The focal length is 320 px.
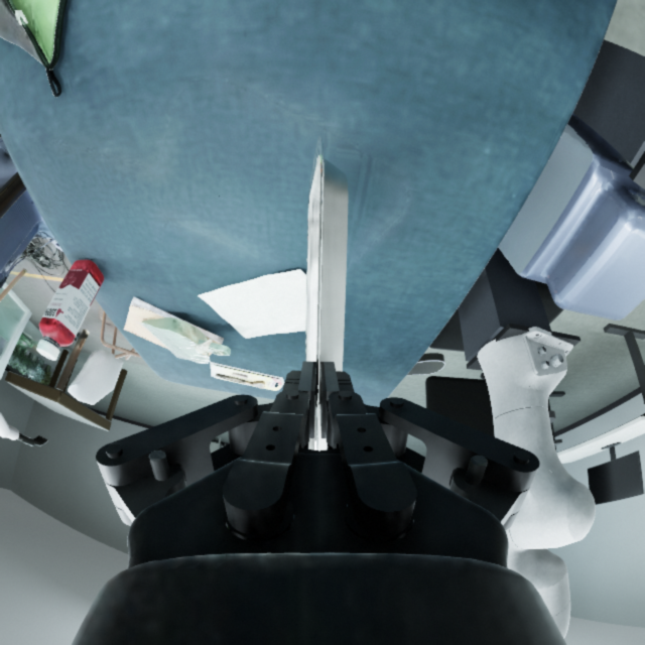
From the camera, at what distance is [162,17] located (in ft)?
0.531

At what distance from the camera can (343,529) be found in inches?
2.14

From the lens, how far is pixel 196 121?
0.261 metres

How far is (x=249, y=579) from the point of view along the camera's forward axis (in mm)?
21

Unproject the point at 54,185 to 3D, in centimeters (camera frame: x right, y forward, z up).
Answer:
(-39.3, 31.7, 20.1)

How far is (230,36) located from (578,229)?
50.6cm

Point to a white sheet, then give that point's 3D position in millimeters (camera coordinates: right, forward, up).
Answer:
[241,308], at (-141, 540, 24)

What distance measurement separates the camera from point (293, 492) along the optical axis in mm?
65

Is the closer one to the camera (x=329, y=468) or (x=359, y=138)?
(x=329, y=468)

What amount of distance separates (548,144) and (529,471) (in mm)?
330

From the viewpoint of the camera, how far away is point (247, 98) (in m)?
0.242

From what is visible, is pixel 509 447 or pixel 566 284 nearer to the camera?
pixel 509 447

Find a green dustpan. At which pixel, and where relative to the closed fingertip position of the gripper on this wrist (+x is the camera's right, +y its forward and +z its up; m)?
(190, 345), offset (-0.256, 0.432, -0.014)

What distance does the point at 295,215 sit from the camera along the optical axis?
14.29 inches

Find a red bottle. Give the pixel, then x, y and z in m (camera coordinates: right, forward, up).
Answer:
[83,294], at (-0.411, 0.435, 0.048)

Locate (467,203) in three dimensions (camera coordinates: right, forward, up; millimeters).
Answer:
(164, 317, 136)

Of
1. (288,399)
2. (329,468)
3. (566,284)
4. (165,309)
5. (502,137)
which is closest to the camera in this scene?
(329,468)

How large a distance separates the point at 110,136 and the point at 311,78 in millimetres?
242

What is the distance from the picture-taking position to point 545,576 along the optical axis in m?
0.301

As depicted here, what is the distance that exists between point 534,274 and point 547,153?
0.272 metres

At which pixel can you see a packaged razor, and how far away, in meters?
[255, 380], 0.808 meters
